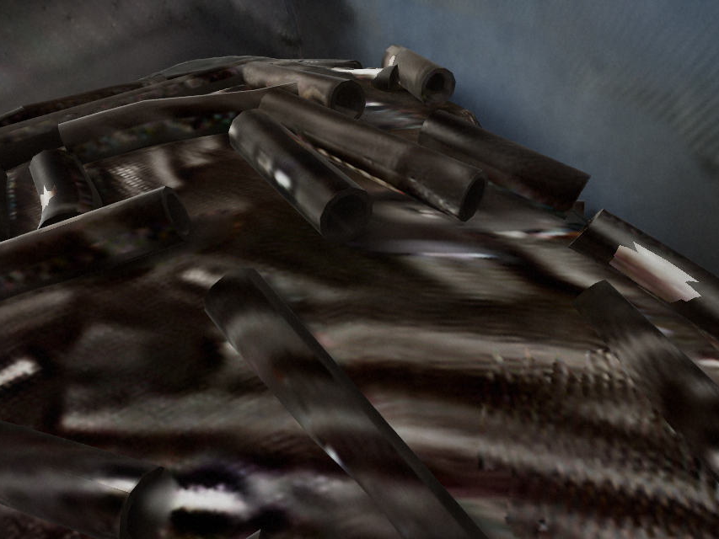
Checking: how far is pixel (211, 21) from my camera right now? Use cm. 31.6
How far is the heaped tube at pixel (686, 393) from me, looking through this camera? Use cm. 11.3
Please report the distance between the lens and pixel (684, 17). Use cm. 15.1
